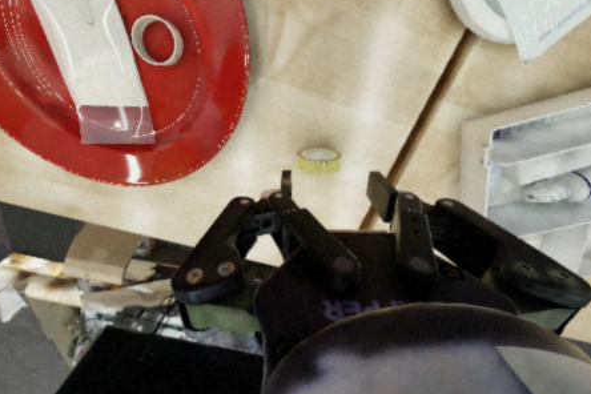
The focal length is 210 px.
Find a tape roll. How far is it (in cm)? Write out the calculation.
Location: (317, 161)
Edges: (296, 161), (340, 161)
Apparent span = 340 - 296 = 44 px
Physical span ≈ 4.1 cm
Distance from the camera = focal length × physical span / apparent span = 210 × 4.1 / 44 = 19.6 cm
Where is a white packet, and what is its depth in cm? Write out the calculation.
Location: (69, 3)
Edges: (52, 51), (123, 25)
Apparent span = √((123 - 52)² + (51 - 25)²) = 76 px
Physical span ≈ 6.6 cm
Distance from the camera = focal length × physical span / apparent span = 210 × 6.6 / 76 = 18.2 cm
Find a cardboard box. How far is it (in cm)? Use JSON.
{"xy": [144, 270], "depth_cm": 133.8}
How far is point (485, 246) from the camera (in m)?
0.103
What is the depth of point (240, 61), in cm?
18.0
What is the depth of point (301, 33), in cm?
19.4
